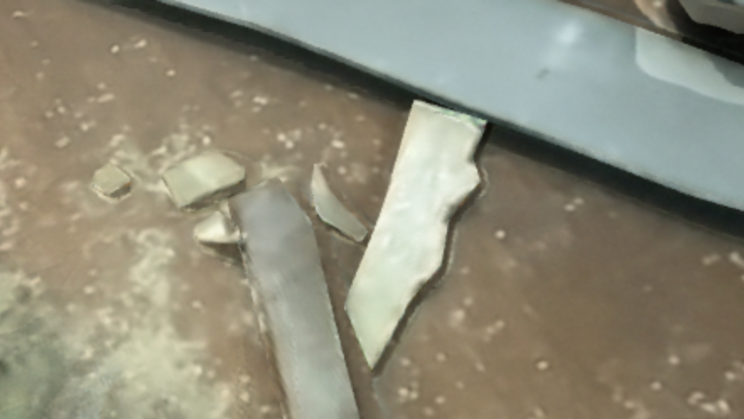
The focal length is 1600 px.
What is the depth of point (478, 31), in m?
0.290
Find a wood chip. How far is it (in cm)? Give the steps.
Location: (210, 166)
Opposite edges: (168, 190), (237, 161)
Span in pixels = sqrt((237 - 168)^2 + (190 - 161)^2) = 75 px
Real span ≈ 1.3 cm
Depth = focal length * real span / span in pixels = 1600 * 1.3 / 75 = 27.7 cm
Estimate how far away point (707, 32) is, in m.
0.293
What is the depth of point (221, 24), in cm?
29.9
